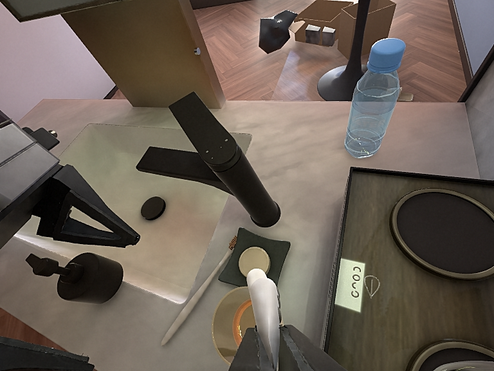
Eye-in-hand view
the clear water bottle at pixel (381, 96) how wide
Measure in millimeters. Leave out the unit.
57

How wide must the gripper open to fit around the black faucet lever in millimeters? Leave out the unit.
43

